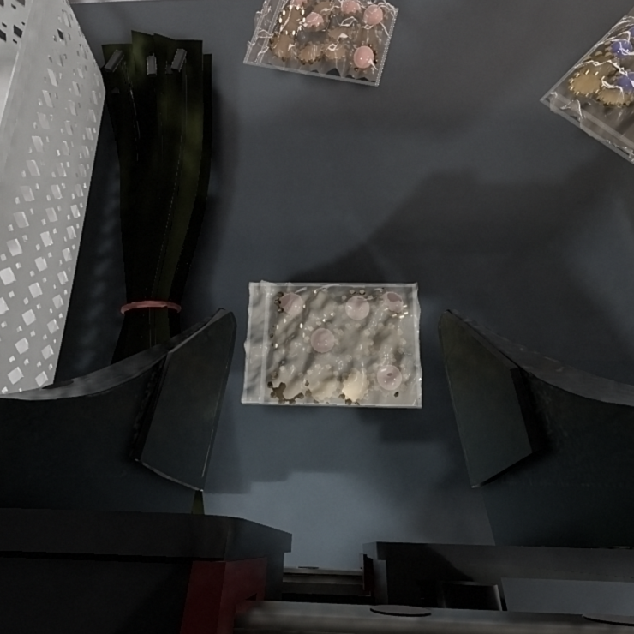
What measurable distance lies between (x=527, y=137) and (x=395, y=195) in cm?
8.1

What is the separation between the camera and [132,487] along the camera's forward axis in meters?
0.085

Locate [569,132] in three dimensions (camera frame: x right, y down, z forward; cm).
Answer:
(13.8, -10.1, 19.4)

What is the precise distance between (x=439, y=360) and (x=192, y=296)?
126 mm

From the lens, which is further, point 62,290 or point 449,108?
point 449,108

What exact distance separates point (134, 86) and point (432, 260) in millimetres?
189

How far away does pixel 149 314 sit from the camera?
162mm

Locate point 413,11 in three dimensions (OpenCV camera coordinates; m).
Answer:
(0.060, -0.189, 0.218)

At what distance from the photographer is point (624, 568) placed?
0.218ft

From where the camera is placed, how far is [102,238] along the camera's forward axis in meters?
0.191

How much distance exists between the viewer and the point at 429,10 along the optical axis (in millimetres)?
218

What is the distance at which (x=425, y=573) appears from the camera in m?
0.067

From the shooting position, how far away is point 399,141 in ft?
0.647

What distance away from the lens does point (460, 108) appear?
201 mm

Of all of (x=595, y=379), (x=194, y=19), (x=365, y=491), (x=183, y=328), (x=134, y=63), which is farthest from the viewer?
(x=194, y=19)

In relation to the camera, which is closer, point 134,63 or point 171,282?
point 171,282

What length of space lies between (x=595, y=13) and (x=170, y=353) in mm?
306
